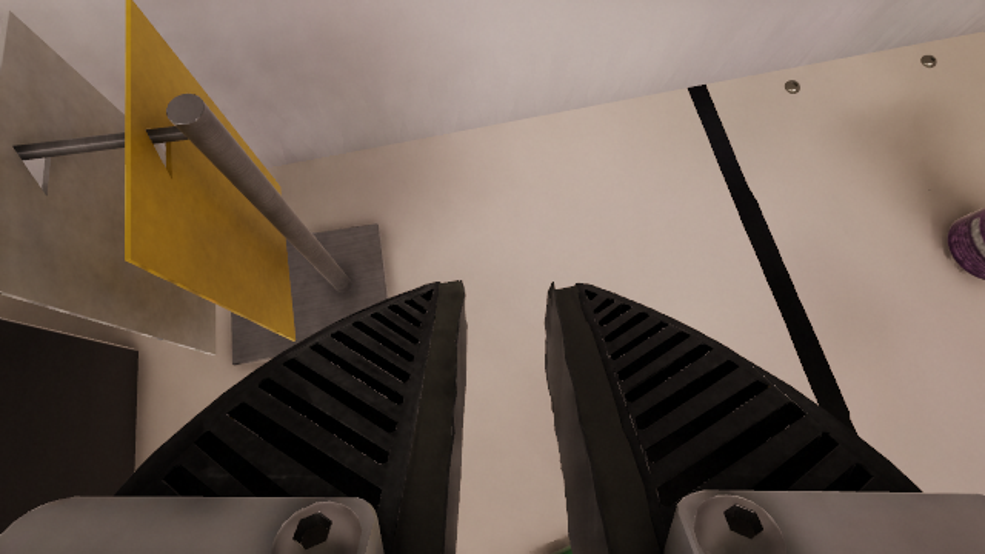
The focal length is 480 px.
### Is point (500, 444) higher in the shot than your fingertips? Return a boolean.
False.

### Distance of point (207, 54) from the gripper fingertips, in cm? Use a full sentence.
The Euclidean distance from the gripper fingertips to point (207, 54) is 27.2 centimeters.

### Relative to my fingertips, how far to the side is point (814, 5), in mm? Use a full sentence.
The horizontal offset in the image from the tool tip to point (814, 5) is 240 millimeters right.

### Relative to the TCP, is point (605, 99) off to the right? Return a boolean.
True

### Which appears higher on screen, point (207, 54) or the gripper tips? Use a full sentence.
Point (207, 54) is higher in the picture.

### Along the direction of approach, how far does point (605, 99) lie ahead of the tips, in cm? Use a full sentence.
The fingertips would draw even with point (605, 99) after a forward move of 34.7 centimeters.

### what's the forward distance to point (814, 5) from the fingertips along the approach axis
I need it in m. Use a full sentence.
Point (814, 5) lies ahead of the gripper tips, along the gripper axis, by 0.327 meters.

